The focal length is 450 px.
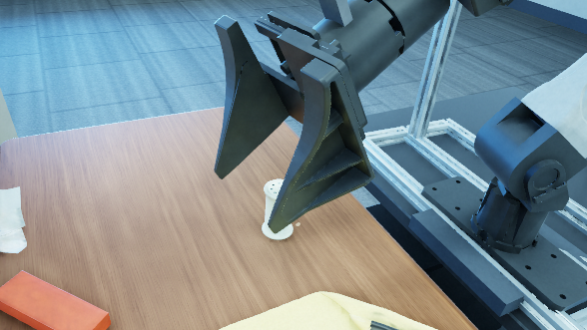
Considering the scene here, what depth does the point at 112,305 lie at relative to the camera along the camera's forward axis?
1.132 feet

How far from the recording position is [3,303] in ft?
1.064

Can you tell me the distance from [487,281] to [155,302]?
1.055 feet

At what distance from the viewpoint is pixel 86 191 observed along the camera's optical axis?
0.454 m

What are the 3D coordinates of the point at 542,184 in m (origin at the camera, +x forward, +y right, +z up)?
(0.415, 0.230, -0.018)

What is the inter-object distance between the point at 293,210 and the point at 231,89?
0.342ft

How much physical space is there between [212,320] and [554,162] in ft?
1.066

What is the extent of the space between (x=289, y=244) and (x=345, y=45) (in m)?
0.198

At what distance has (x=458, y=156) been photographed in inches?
27.02

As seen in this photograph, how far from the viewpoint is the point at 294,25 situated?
27.7 centimetres

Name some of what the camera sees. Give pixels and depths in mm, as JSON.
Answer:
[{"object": "red block", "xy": [54, 321], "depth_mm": 315}]

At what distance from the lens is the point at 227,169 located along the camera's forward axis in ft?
1.183

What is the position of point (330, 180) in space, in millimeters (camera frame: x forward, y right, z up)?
(313, 26, -11)

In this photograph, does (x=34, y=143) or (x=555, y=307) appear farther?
(x=34, y=143)

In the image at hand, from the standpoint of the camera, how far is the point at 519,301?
1.454ft

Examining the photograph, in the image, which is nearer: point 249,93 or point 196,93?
point 249,93

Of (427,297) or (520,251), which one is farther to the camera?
(520,251)

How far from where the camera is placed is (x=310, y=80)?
246 mm
